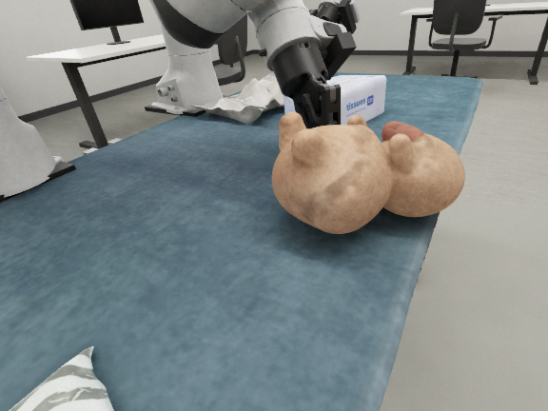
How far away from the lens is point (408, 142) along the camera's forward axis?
34.7 cm

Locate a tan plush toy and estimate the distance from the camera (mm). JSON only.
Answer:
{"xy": [401, 172], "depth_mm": 359}

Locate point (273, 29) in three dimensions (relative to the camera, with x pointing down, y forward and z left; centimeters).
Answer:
(-24.6, 45.4, 0.0)

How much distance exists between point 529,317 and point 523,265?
10.87 inches

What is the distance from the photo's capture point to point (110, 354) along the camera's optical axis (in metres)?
0.30

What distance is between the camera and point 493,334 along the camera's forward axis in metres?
1.04

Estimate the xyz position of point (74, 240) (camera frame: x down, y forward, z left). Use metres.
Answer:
(0.046, 0.456, 0.267)

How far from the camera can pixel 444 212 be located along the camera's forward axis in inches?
63.83

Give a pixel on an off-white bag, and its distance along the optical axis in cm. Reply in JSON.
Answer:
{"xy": [243, 107], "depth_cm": 78.2}

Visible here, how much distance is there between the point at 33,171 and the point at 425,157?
641 mm

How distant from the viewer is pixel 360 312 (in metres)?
0.30

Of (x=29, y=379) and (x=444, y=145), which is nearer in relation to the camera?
(x=29, y=379)

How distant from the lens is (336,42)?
0.47 meters

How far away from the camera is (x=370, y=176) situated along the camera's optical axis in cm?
33.0

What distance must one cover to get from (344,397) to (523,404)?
0.98 meters

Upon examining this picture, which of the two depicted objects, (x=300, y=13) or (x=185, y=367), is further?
(x=300, y=13)

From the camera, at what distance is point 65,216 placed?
51.1 centimetres

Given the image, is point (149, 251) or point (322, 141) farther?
point (149, 251)

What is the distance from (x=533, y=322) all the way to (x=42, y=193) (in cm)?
143.5
